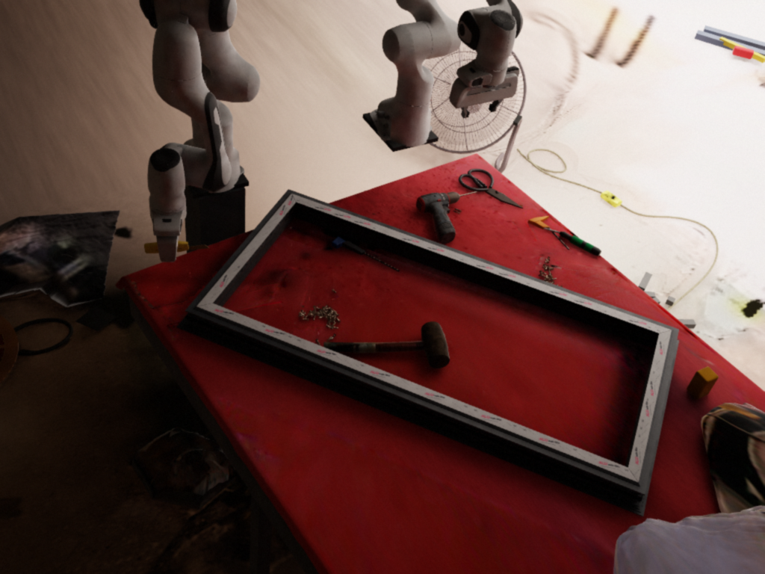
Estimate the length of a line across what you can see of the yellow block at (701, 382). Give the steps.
Real size ≈ 8.4 cm
Edges: (693, 396), (711, 368)
Apparent size = √((711 − 693)² + (396 − 368)²) = 33 px
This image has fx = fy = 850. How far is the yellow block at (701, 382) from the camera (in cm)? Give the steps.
Depth = focal length × real size / apparent size = 850 × 8.4 / 33 = 216.4 cm
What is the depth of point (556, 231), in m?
2.55
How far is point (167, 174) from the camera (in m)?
1.99
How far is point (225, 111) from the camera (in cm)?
230.8
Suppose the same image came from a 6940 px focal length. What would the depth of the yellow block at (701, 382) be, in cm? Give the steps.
Depth = focal length × real size / apparent size = 6940 × 8.4 / 33 = 1766.5 cm
